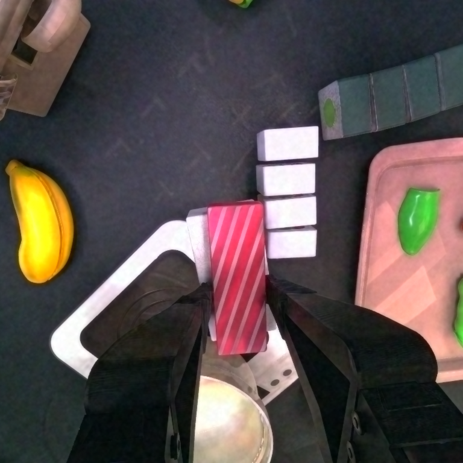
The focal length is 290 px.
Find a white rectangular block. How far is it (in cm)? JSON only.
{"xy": [303, 178], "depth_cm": 20.2}
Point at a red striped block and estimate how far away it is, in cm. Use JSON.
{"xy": [242, 303], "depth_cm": 13.9}
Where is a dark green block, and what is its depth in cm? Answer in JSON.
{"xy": [419, 96], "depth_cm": 19.2}
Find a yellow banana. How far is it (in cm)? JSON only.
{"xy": [41, 256], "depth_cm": 21.2}
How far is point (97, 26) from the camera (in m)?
0.205
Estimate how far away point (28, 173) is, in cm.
20.7
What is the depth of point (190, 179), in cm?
23.5
